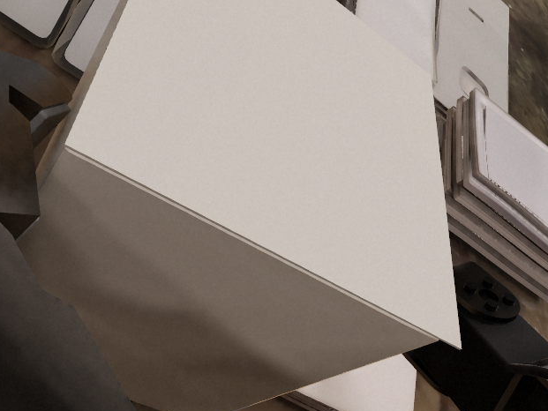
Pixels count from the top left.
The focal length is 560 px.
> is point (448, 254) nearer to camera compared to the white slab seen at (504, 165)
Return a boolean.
true
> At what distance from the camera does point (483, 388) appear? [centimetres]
Approximately 16.4 centimetres.
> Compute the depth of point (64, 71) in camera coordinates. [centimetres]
Roughly 30.4 centimetres from the viewpoint.
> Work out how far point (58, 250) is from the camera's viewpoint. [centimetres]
Maybe 14.7 centimetres.
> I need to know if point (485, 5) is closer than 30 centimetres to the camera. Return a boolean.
false
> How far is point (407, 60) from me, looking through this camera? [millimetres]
I'd estimate 219 millimetres.
